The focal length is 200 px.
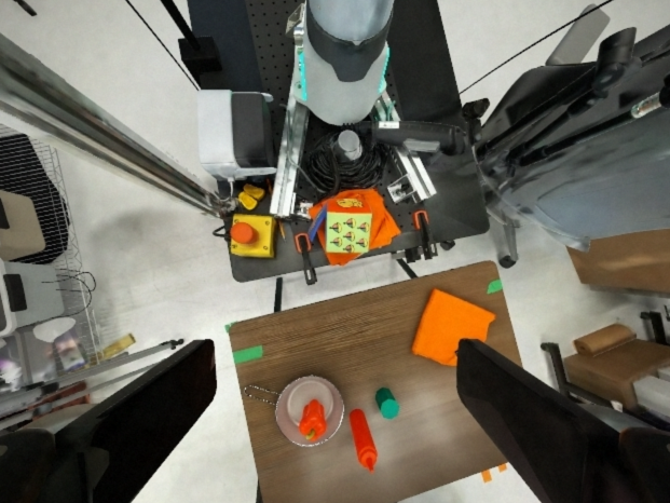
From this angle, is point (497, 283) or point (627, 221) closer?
point (497, 283)

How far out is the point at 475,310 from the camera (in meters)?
0.451

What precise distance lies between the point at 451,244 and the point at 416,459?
0.980 m

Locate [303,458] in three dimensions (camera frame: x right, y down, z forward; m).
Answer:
(-0.065, 0.432, 0.425)

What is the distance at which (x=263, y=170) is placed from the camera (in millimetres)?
395

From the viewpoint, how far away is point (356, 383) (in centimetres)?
44.3

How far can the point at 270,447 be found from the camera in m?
0.422

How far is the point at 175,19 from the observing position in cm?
37.4

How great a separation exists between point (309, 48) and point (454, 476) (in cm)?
87.0

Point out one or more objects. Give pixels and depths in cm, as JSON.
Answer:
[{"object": "colourful soft picture cube", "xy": [342, 239], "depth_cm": 35.3}, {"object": "red-orange artificial pepper", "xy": [311, 431], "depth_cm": 37.0}, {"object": "rounded box", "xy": [222, 140], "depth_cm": 37.1}, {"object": "coiled black cable", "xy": [338, 179], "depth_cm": 39.7}, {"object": "yellow emergency stop box", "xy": [250, 239], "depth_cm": 34.6}, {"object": "grey cylinder", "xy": [350, 139], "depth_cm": 37.7}]

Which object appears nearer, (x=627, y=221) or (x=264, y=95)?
(x=264, y=95)

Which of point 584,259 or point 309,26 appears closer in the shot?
point 309,26

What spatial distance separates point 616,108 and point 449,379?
63.0 cm

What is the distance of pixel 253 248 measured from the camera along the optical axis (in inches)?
15.29

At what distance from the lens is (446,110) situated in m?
0.496

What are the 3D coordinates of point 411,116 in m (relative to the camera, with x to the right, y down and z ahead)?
(0.183, -0.323, 0.488)

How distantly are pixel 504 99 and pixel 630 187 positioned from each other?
0.356 m

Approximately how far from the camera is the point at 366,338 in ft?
1.478
